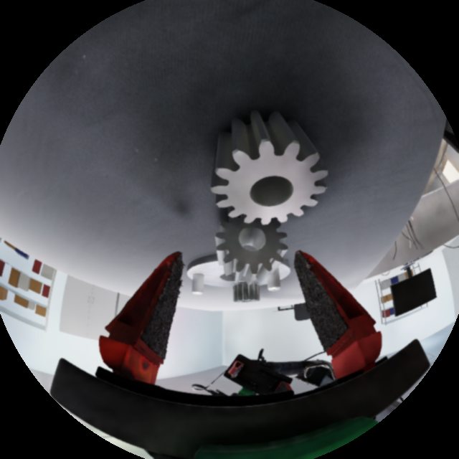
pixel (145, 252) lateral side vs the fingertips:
left
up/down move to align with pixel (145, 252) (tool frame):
down: 3.8 cm
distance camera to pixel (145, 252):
17.1 cm
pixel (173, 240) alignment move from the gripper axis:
left: 5.6 cm, down: 1.1 cm
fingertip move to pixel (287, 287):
right: 12.1 cm, down: 20.6 cm, forward: 15.5 cm
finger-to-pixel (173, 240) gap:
7.2 cm
